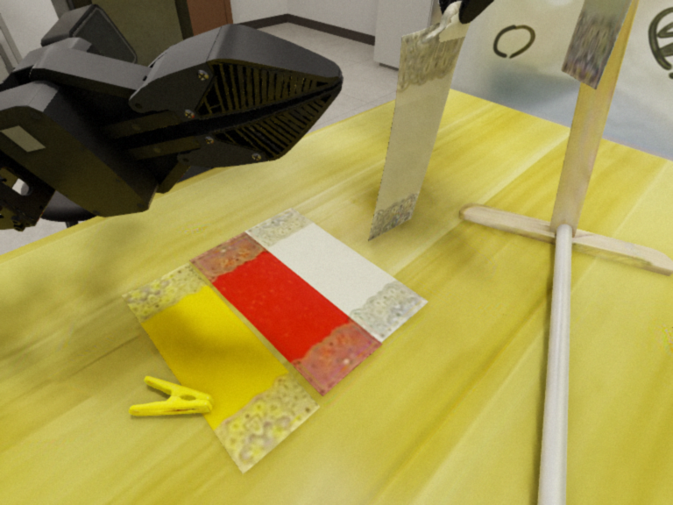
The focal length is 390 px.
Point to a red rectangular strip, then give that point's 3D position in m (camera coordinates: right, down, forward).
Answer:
(338, 342), at (0.002, 0.078, 0.335)

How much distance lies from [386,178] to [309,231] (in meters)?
0.12

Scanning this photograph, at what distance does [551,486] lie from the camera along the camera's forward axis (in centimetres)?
23.7

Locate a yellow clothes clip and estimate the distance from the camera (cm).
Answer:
[186, 398], 29.3 cm

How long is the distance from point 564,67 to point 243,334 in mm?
341

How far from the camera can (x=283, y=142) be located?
196mm

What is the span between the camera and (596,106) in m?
0.35

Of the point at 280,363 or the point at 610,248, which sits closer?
the point at 280,363

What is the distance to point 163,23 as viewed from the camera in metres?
0.53

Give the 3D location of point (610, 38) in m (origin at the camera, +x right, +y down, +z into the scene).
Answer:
(0.170, -0.133, 0.240)

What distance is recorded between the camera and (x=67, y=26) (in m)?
0.27

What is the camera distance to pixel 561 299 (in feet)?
1.14

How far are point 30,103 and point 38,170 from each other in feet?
0.17

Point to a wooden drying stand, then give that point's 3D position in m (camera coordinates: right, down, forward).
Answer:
(577, 152), at (0.236, -0.098, 0.377)

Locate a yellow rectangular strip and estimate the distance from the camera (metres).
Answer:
[262, 383], 0.306 metres

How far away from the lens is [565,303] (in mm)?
345

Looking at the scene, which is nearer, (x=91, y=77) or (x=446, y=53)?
(x=91, y=77)

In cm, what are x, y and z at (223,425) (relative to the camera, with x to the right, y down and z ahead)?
(-8.2, 12.6, 28.1)

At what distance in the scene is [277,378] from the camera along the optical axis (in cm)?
30.9

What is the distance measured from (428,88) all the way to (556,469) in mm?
295

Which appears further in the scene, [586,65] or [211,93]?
[586,65]
